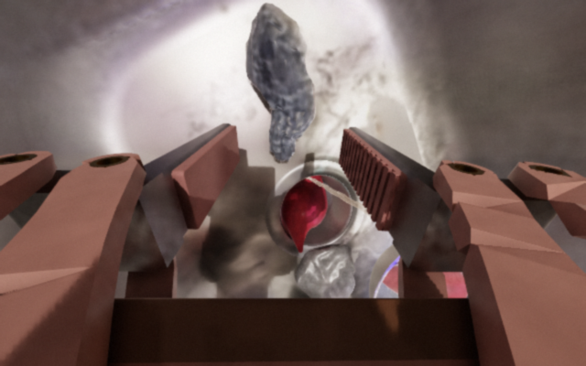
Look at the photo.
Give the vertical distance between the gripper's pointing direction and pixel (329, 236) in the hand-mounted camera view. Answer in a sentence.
The gripper's vertical error to pixel (329, 236), expressed in its own frame, is 13.1 cm down.

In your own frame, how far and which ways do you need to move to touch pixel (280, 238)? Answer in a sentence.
Getting the fingertips onto pixel (280, 238) requires moving 1.0 cm to the left, 11.7 cm down and 4.8 cm forward.

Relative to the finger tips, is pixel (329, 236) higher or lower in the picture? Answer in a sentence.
In the picture, pixel (329, 236) appears lower than the finger tips.

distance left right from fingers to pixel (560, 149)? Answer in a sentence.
The lateral shift required before the jaws line up with pixel (560, 149) is 18.2 cm to the right.

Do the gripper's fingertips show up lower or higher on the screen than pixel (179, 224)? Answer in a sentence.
The gripper's fingertips are higher in the shot.

